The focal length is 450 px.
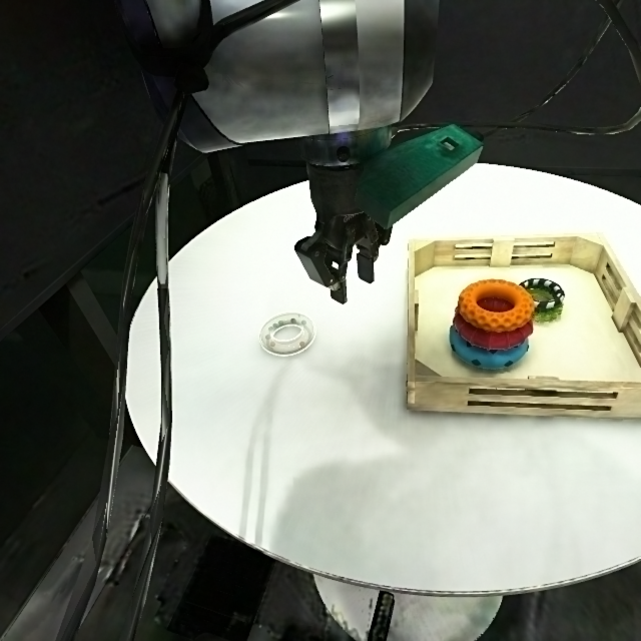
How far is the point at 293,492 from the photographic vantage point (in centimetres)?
47.8

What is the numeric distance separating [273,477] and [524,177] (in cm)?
80.3

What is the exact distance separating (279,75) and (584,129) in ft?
0.845

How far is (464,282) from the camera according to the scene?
69.9 centimetres

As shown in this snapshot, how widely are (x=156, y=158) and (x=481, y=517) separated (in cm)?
41.7

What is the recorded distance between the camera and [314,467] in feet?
1.630

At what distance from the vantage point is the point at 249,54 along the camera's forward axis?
246 mm

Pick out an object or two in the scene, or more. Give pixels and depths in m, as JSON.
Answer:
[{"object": "orange ring", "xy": [504, 287], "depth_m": 0.560}, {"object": "clear ring", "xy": [278, 321], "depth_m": 0.664}]

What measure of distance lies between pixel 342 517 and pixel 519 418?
9.06 inches

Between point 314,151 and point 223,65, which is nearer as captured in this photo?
point 223,65

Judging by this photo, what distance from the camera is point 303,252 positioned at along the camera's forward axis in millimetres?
446

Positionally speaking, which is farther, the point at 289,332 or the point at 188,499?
the point at 289,332

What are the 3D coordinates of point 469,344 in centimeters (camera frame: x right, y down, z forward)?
(18.6, 3.0, 56.1)

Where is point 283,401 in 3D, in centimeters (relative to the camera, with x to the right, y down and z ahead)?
(-4.7, 10.3, 57.3)

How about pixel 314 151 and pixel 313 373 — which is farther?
pixel 313 373

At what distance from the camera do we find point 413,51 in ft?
0.813

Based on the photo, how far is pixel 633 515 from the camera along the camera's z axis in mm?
417

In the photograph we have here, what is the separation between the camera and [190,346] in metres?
0.676
